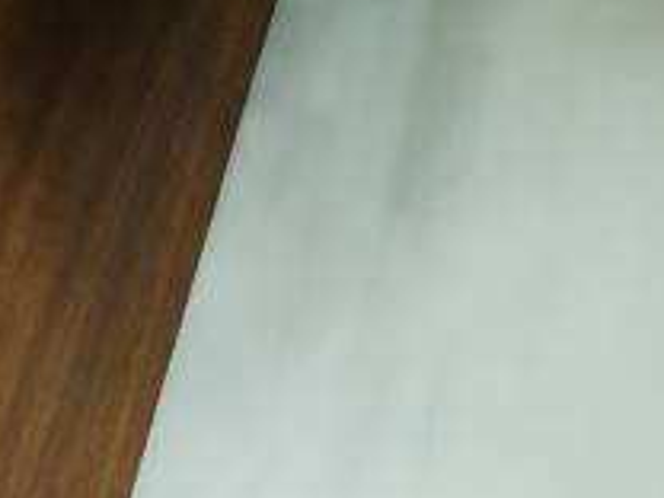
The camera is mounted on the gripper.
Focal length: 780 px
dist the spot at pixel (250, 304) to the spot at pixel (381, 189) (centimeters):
10.1
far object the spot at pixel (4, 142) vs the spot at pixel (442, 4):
spot at pixel (442, 4)
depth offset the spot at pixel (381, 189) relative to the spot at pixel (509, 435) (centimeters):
8.7
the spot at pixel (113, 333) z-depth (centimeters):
41.3
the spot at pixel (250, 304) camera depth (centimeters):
45.3
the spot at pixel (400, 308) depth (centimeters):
41.4
